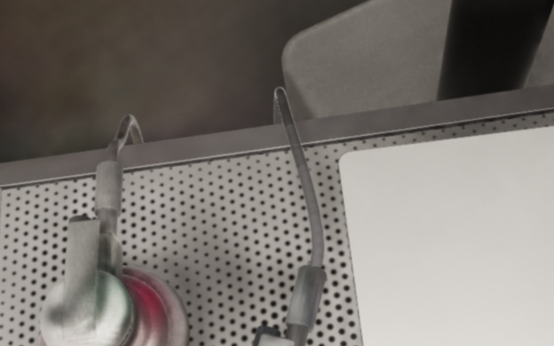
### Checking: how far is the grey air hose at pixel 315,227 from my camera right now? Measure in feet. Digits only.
2

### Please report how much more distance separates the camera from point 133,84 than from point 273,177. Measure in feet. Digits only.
3

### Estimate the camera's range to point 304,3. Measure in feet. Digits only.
6

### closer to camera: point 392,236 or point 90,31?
point 392,236

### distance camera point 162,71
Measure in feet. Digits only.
6

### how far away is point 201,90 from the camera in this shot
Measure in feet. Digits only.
6

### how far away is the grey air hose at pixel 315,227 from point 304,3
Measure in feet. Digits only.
4

